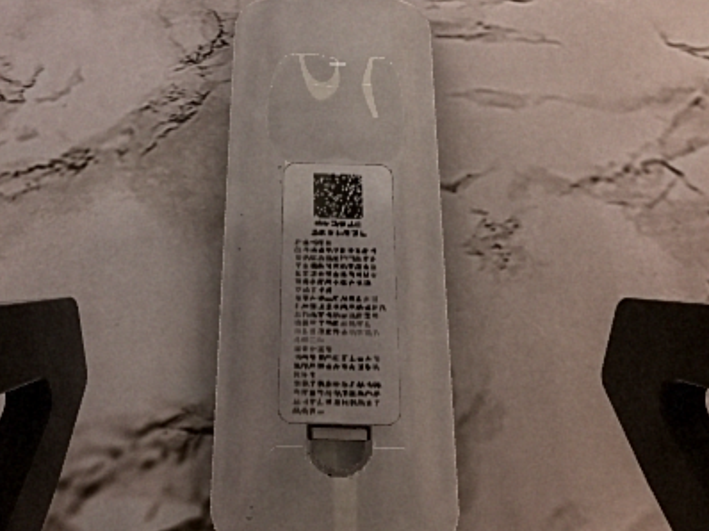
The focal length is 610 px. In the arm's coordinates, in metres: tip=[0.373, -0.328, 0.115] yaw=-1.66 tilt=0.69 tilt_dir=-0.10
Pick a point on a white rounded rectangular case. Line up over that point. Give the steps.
White rounded rectangular case: at (298, 98)
Going straight down, the gripper lands at: (329, 369)
Gap right in the image ≈ -0.006 m
Gap up in the image ≈ 0.065 m
Image right, in the arm's axes = (cos(yaw), sin(yaw)) = (cos(-1.66), sin(-1.66)) = (-0.089, -0.996)
Image up, in the arm's axes = (-sin(yaw), cos(yaw)) = (0.996, -0.089)
Move = gap right × image right + gap up × image up = -0.006 × (-0.089, -0.996) + 0.065 × (0.996, -0.089) = (0.065, 0.000) m
Target = tip + move = (0.373, -0.328) + (0.065, 0.000) = (0.438, -0.328) m
Length of the move = √(0.065² + 0.000²) = 0.065 m
Lined up to begin with (within 0.02 m)? 0.065 ≥ 0.02, so no
